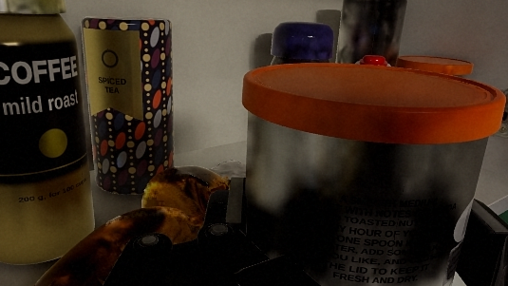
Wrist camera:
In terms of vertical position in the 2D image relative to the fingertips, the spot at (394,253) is further down.
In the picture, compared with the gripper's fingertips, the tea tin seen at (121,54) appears higher.
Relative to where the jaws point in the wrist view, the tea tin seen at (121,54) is 0.035 metres up.
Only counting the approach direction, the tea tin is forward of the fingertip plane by 0.175 metres.
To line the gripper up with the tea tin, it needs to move 0.139 metres to the left.
